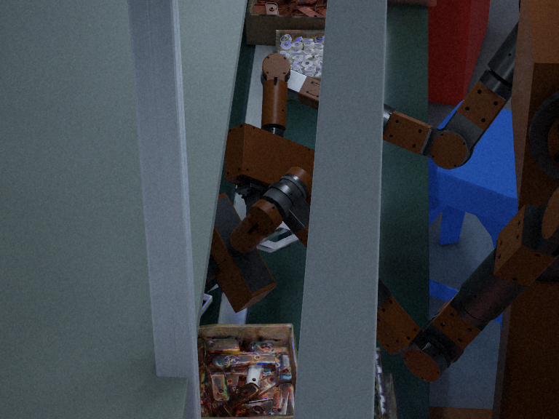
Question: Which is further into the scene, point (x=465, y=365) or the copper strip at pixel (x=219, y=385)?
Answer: point (x=465, y=365)

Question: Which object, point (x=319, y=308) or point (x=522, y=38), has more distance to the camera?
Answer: point (x=522, y=38)

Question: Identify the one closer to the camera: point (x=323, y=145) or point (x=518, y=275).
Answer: point (x=323, y=145)

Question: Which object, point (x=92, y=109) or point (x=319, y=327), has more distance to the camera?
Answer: point (x=92, y=109)

